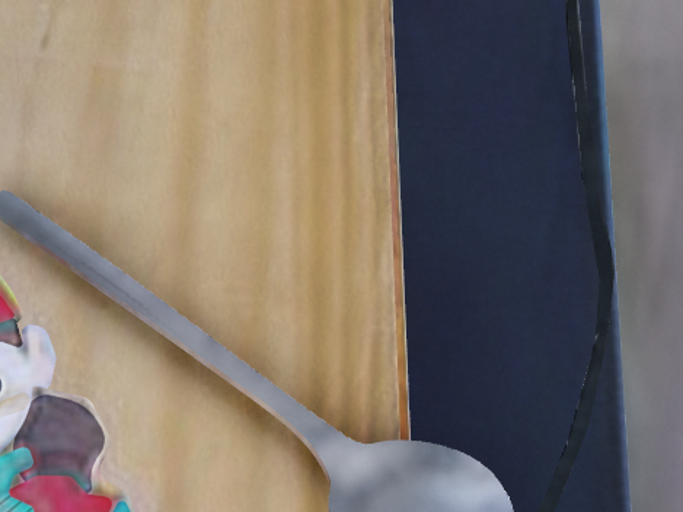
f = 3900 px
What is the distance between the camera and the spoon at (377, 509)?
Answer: approx. 91.4 centimeters
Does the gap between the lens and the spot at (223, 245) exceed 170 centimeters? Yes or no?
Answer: no
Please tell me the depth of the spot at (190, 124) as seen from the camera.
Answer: approx. 97.3 centimeters
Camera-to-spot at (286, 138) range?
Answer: approx. 96.9 centimeters
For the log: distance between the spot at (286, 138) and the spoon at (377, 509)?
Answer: approx. 10.7 centimeters
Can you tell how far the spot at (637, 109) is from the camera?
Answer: approx. 207.5 centimeters
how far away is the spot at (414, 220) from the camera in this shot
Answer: approx. 157.9 centimeters
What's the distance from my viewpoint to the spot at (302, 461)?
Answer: approx. 92.3 centimeters
